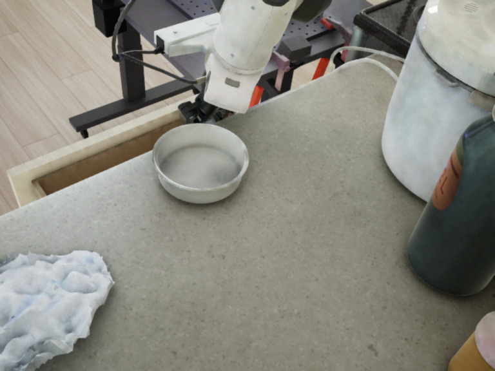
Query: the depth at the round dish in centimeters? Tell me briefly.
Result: The round dish sits 81.6 centimeters from the camera.
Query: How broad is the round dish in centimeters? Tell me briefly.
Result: The round dish is approximately 13.3 centimeters in width.
